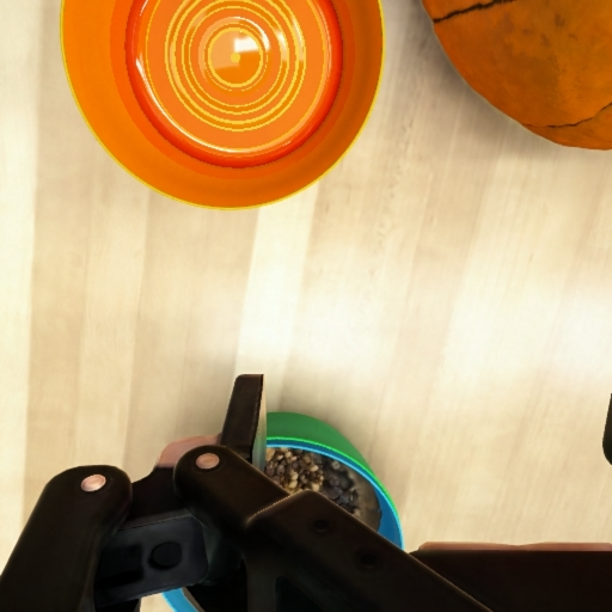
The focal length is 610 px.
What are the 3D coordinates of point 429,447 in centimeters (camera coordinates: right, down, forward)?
(6.8, 7.8, 33.5)

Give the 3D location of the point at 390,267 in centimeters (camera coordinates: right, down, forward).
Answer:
(4.2, -1.9, 30.3)

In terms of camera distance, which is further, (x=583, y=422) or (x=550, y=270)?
(x=583, y=422)

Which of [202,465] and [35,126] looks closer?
[202,465]

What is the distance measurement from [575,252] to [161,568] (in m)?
0.26

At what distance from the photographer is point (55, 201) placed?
11.45 inches

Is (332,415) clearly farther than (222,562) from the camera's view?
Yes

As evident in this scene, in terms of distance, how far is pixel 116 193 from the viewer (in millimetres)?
290

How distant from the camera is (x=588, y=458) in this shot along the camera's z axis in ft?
1.11

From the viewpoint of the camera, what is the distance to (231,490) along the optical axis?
0.10 metres

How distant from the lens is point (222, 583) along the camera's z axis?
0.11 meters

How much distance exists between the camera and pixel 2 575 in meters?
0.08

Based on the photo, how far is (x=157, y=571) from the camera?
0.10 meters

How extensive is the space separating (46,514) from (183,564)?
0.03 metres

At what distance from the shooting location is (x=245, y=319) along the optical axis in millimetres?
311

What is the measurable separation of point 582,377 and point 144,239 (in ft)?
0.78
